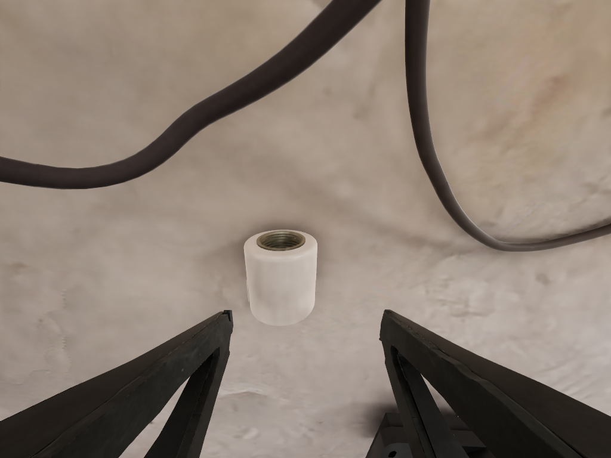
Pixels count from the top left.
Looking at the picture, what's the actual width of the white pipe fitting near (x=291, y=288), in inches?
1.5 inches
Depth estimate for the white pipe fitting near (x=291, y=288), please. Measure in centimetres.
9.6 centimetres
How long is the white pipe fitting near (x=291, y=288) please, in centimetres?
5.6 centimetres
